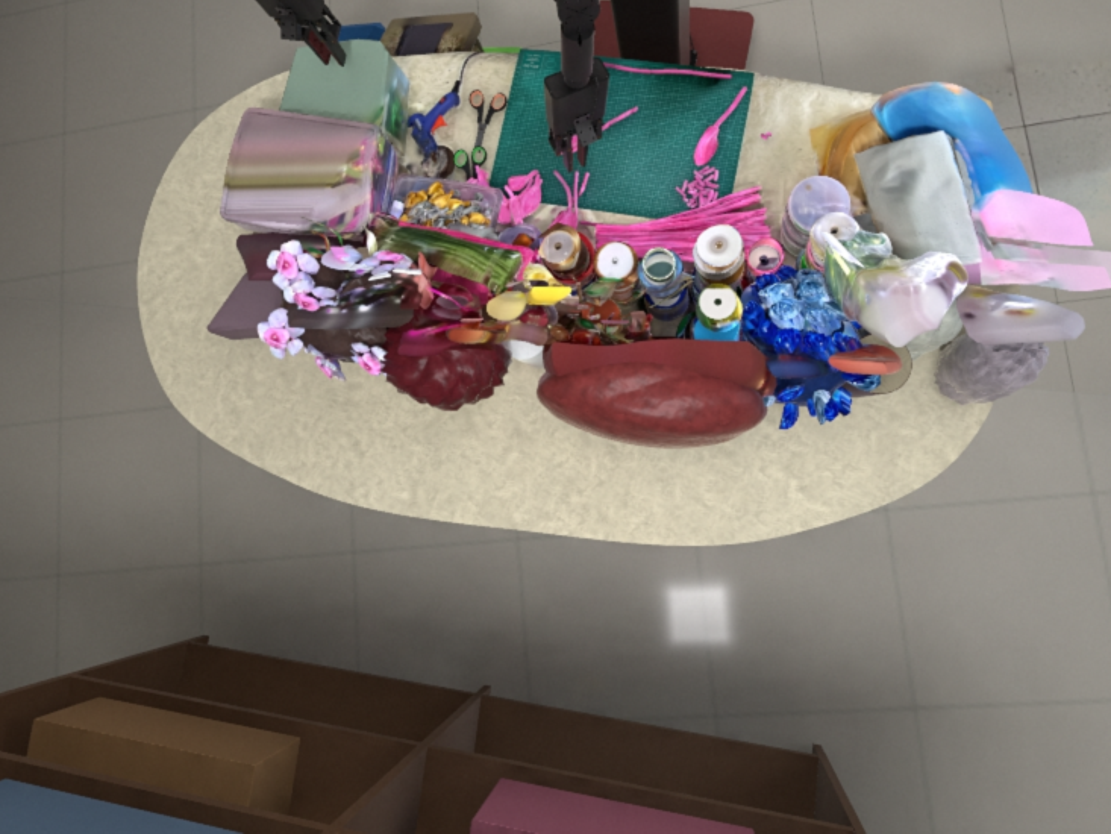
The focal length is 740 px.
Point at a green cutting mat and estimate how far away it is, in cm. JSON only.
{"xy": [670, 125], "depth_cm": 136.8}
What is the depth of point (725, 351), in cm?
104.1
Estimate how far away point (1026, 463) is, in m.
1.866
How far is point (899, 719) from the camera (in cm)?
184.0
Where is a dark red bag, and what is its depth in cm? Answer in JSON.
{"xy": [582, 391], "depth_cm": 108.3}
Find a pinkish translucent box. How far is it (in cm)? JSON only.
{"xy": [309, 150], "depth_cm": 131.6}
